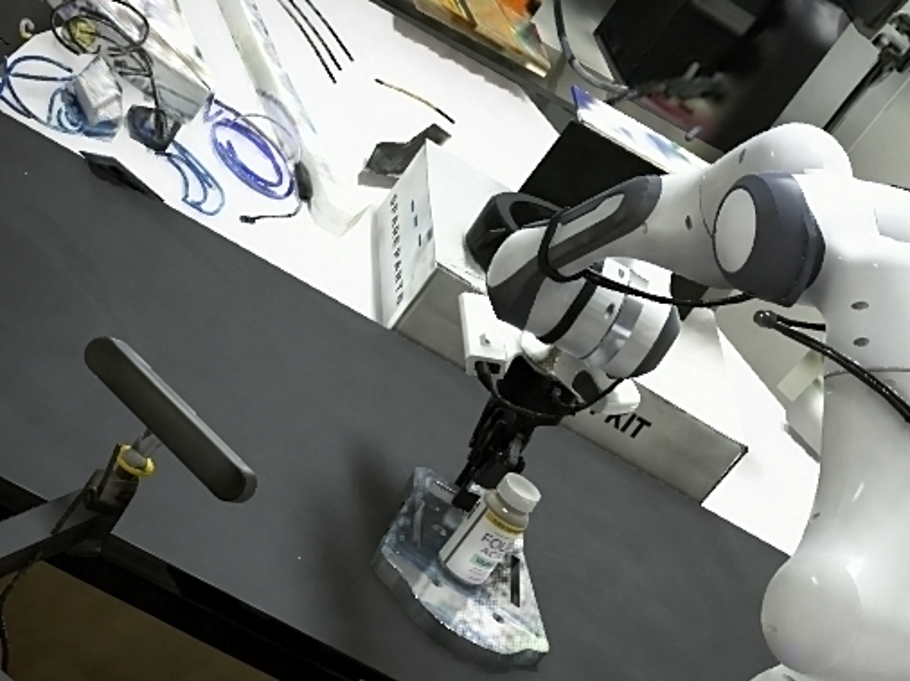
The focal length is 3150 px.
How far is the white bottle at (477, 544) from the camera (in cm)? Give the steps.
Physical span ≈ 8.9 cm
Endpoints: (453, 576), (509, 504)
Span in the image = sqrt((509 - 453)^2 + (576 - 504)^2) = 91 px
Depth = focal length * physical span / span in the image = 3150 * 8.9 / 91 = 308.1 cm
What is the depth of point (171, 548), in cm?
273.0
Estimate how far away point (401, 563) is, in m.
2.928
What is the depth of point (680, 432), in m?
3.492
